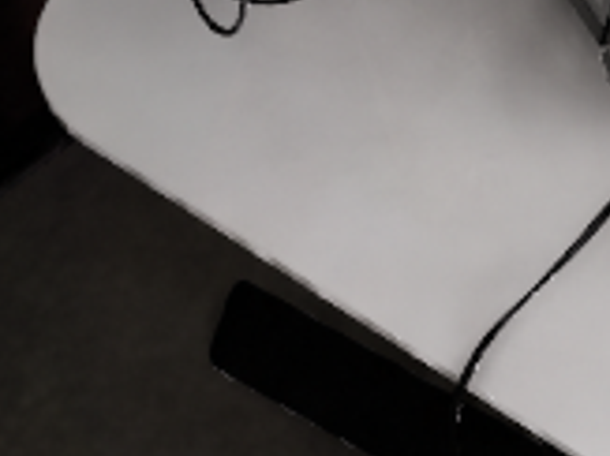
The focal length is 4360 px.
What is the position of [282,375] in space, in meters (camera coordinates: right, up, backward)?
(-0.019, -0.125, -3.699)

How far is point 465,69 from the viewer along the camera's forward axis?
3018 mm

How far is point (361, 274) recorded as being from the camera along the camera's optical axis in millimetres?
2971

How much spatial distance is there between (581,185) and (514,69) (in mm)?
97

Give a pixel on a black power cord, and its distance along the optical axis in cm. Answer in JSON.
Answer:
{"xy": [600, 218], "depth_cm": 292.6}

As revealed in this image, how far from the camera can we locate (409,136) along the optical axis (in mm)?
3003

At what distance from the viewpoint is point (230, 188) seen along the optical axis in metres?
2.995

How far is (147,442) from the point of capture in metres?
3.715

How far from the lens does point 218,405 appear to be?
3723mm

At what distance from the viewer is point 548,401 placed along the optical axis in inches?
115.60

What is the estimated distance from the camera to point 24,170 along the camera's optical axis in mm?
3698

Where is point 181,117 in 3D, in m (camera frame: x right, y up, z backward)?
(-0.085, 0.076, -3.014)
